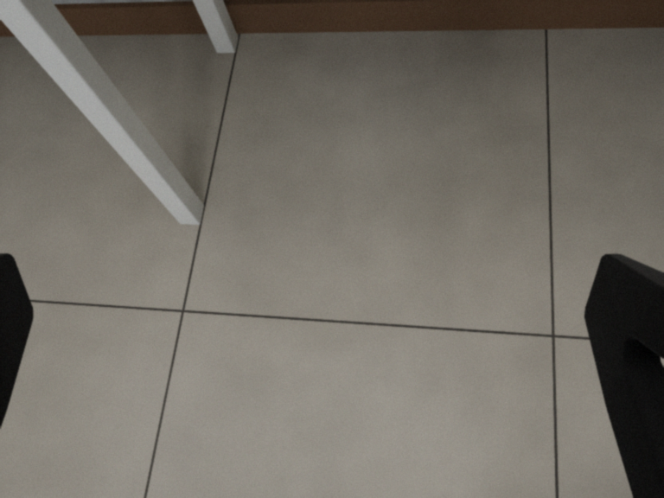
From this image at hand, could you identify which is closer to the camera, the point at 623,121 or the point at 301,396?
the point at 301,396

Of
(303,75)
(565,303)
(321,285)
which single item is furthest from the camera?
(303,75)

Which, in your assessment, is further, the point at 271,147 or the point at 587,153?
the point at 271,147

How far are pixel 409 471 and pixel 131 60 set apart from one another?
0.96 metres

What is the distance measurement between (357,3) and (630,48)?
0.50m

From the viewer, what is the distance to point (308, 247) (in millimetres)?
1064

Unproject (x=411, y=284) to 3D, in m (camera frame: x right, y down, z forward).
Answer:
(0.130, 0.058, 1.012)

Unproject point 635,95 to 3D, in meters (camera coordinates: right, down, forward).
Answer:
(0.531, -0.268, 1.085)

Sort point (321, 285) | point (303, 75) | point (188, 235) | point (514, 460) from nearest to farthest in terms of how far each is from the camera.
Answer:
point (514, 460), point (321, 285), point (188, 235), point (303, 75)

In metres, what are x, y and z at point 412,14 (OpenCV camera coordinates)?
(0.152, -0.441, 1.166)

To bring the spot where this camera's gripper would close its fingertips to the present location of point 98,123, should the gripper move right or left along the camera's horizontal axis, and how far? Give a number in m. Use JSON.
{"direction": "left", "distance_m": 0.304}

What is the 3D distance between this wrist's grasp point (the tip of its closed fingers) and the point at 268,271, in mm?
955

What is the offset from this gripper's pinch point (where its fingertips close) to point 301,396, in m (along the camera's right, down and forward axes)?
(-0.044, 0.224, 0.860)

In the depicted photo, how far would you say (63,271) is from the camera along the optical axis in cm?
111.5

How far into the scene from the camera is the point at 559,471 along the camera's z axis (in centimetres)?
87.6

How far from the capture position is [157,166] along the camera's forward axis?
0.93 m

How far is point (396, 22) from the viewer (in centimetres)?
119.2

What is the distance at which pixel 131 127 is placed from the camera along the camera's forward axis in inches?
33.53

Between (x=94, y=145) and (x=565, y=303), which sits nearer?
(x=565, y=303)

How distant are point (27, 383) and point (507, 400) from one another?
2.562 feet

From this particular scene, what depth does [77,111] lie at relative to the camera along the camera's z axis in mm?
1251

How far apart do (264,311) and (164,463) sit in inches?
11.04

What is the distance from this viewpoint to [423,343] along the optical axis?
97.3 cm

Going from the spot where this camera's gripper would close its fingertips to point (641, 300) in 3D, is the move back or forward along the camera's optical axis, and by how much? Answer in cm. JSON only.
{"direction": "back", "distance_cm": 1.7}

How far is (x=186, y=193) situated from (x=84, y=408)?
1.275 feet

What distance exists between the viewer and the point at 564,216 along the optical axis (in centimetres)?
101.9

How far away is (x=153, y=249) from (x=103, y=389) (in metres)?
0.25
